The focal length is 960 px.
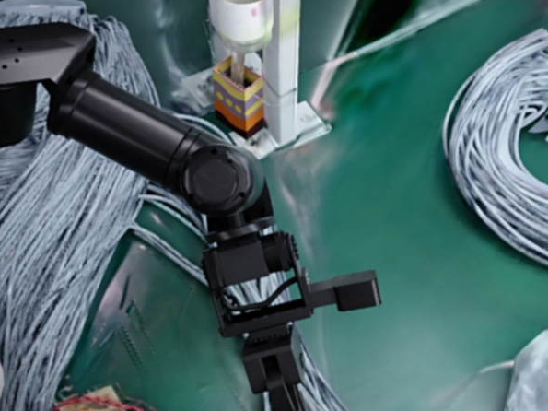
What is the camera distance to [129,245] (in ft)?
4.80

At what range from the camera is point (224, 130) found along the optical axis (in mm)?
1590

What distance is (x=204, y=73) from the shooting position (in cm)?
166.1

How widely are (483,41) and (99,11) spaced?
0.69 meters

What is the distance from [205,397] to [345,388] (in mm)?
191

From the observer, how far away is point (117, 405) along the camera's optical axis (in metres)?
1.30

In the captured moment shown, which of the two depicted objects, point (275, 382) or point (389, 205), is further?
point (389, 205)

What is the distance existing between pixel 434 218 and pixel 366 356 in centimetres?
25.6

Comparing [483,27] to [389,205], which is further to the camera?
[483,27]

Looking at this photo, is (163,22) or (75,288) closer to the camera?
(75,288)

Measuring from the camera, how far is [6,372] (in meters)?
1.34

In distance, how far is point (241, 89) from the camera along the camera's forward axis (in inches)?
57.99

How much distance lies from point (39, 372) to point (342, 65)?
28.92 inches

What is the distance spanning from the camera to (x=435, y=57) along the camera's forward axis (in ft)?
5.50

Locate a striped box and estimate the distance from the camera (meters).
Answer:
[240,105], 1.507 meters

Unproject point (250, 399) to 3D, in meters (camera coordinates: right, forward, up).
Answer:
(-0.033, 1.323, -0.264)

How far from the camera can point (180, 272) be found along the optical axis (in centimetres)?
143.6

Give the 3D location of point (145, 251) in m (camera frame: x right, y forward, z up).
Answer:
(-0.195, 1.457, -0.069)
